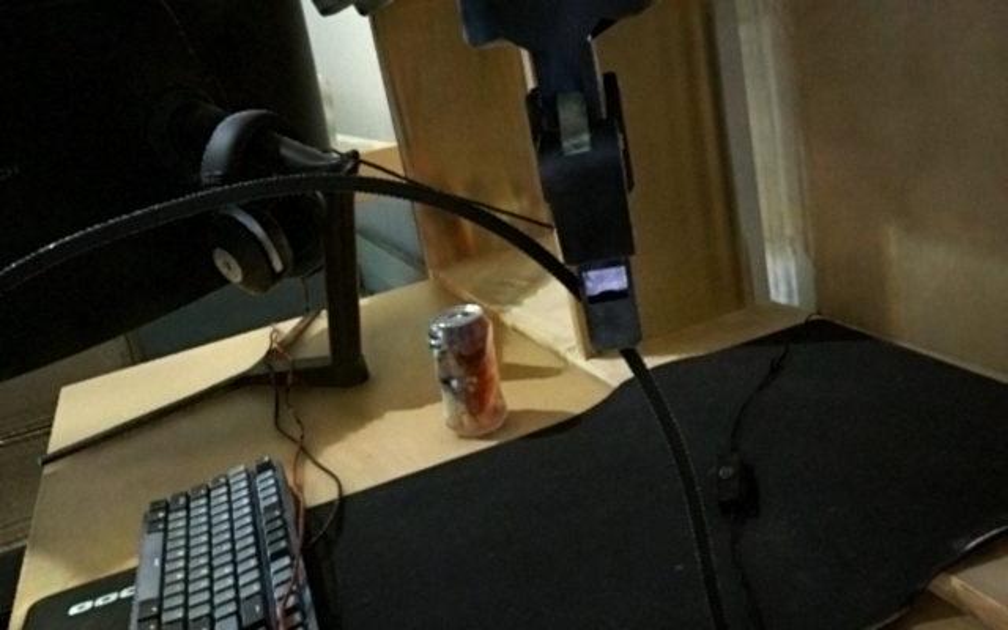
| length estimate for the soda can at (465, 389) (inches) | 5.1 |
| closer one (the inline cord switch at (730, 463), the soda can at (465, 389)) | inline cord switch |
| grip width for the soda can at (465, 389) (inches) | 2.4 |
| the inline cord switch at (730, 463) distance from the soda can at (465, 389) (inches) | 11.4 |
